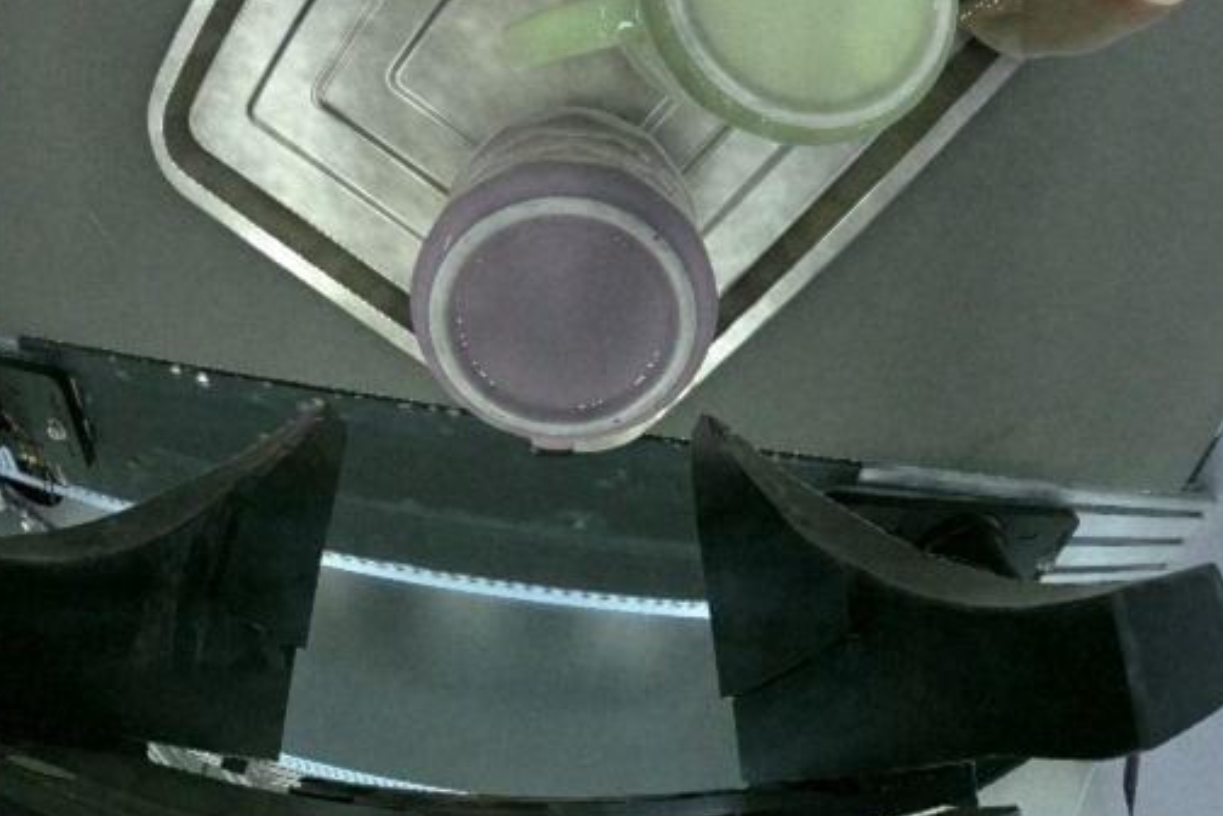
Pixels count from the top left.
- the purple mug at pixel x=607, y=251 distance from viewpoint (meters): 0.15
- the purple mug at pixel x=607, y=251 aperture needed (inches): 3
